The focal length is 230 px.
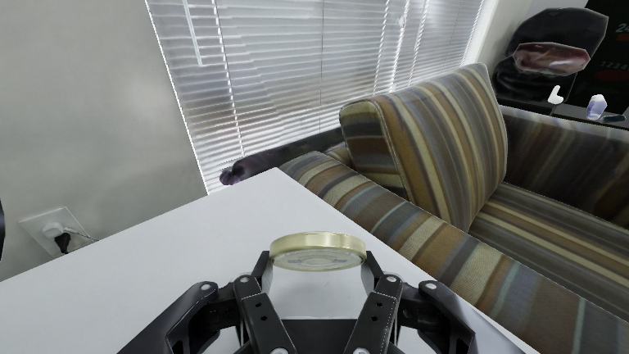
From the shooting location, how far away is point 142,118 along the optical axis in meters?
0.54

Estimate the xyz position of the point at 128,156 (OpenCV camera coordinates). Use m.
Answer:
(-0.448, -0.048, 0.558)

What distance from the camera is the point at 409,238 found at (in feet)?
1.00

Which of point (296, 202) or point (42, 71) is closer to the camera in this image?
point (296, 202)

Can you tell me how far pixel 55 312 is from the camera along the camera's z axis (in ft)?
0.59

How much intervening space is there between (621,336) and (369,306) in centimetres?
30.2

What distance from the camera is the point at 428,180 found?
1.393 ft

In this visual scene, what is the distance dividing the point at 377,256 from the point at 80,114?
0.63 meters

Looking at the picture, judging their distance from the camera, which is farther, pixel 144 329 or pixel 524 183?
pixel 524 183

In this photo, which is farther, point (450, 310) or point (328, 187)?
point (328, 187)

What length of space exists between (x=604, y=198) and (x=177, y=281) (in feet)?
3.22

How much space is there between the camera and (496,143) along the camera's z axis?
25.08 inches

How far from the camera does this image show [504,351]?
7.8 cm

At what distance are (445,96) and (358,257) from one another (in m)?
0.52

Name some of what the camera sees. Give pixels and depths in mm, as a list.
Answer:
- round jar lid (296, 254): 143 mm

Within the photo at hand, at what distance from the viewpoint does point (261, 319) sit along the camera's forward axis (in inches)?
3.47

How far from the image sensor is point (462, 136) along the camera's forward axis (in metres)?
0.52

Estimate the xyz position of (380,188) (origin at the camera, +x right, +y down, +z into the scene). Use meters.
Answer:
(0.113, 0.019, 0.395)
